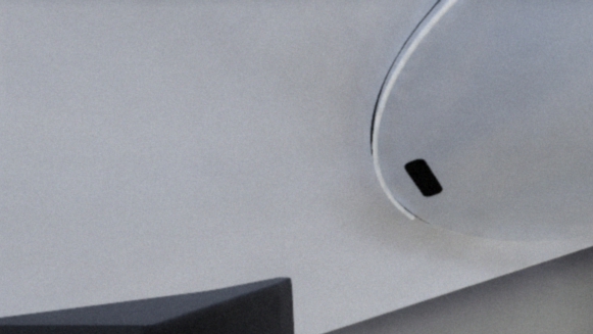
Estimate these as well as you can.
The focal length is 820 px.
Measured left/right from the fingertips, the surface at (60, 278) sits 8 cm left.
Looking down the gripper's axis, the fingertips are behind the surface at (473, 247) by 5 cm.
Measured sideways from the fingers, the position of the surface at (31, 257) is 8 cm left.
